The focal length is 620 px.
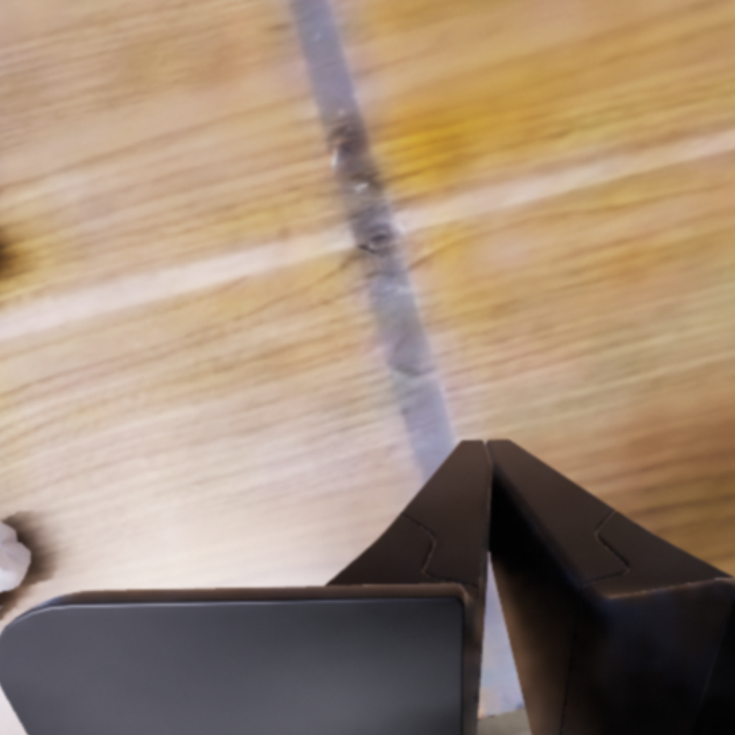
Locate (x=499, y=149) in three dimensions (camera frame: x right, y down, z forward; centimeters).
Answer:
(6.3, -9.1, 30.1)

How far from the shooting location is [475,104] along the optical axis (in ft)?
1.013

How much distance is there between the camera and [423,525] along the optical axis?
69mm

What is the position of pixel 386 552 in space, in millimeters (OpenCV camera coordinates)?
(2, 21, 63)

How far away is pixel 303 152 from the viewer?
31.4 centimetres

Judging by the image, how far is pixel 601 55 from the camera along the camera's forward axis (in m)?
0.307

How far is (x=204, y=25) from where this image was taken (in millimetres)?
339

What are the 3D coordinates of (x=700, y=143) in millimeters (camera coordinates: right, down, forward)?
(151, -93, 288)

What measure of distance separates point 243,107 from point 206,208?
1.98 inches

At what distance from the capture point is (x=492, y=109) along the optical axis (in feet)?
1.007

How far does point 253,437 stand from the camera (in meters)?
0.278

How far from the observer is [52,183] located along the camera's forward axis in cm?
32.7

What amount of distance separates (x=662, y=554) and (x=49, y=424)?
291 mm

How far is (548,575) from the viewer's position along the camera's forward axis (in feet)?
0.211

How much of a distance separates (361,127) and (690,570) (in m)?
0.288
